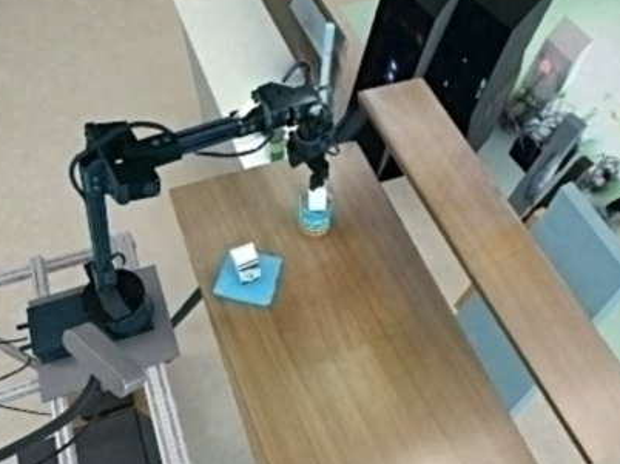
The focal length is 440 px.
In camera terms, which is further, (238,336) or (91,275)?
(238,336)

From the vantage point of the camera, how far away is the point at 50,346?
0.708 meters

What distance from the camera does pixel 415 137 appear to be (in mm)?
956

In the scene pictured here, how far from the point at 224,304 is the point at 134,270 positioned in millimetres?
189

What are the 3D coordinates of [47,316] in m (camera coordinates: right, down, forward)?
(-0.444, 0.144, 0.735)

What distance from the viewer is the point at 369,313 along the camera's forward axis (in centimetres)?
82.7

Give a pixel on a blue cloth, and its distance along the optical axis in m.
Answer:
[269, 265], 0.868 m

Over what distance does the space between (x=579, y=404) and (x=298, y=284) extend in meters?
0.523

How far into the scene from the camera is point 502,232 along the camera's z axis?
2.715 ft

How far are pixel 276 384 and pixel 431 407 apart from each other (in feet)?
0.906

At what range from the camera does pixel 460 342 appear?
2.623 feet

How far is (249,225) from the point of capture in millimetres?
930

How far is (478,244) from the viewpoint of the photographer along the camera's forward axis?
80.9 centimetres

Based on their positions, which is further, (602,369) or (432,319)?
(432,319)

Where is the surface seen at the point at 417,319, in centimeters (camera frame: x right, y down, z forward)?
(20.8, 17.0, 82.3)

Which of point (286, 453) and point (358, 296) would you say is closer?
point (286, 453)

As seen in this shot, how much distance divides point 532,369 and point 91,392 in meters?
0.637

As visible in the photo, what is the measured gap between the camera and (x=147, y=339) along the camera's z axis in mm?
774
